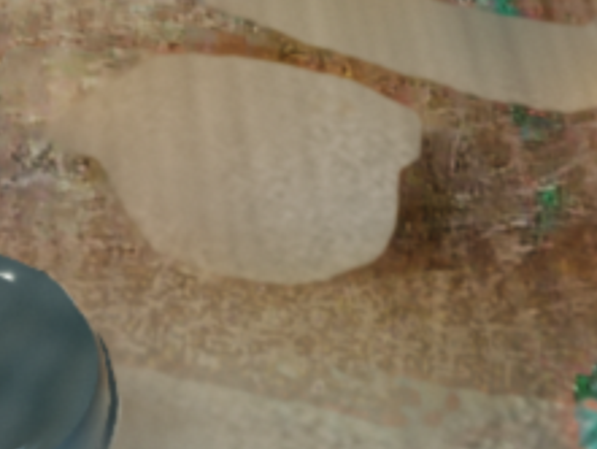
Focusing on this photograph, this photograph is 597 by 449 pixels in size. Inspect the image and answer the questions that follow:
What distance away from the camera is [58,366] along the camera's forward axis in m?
0.357

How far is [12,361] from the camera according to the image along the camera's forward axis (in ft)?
1.168

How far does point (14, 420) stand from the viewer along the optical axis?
34.6 cm

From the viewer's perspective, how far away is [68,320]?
36.6 cm

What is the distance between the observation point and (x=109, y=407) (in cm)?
37.1

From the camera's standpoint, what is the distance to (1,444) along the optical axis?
1.120ft

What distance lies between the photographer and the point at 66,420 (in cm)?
34.5
